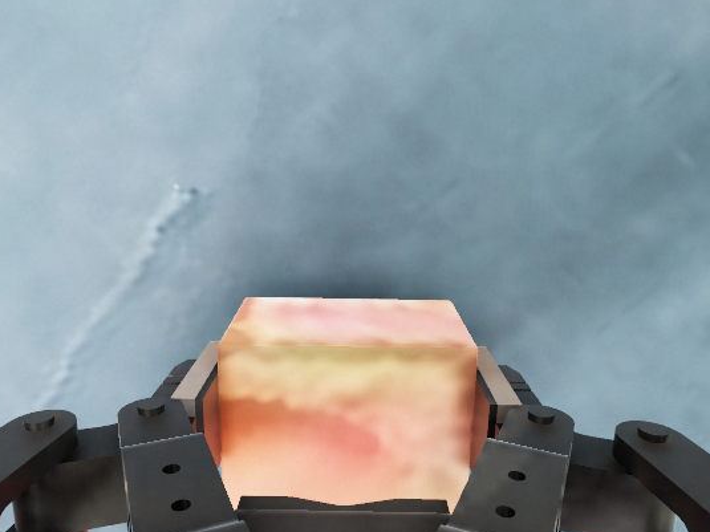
closer: the spot at pixel (305, 468) or the spot at pixel (228, 519): the spot at pixel (228, 519)
closer: the spot at pixel (637, 474) or the spot at pixel (340, 373): the spot at pixel (637, 474)
the spot at pixel (305, 495) distance to camera: 5 in
range to the spot at pixel (430, 433): 5 in
depth to the spot at pixel (211, 357): 5 in
range the spot at pixel (430, 433) to the spot at pixel (211, 357): 2 in
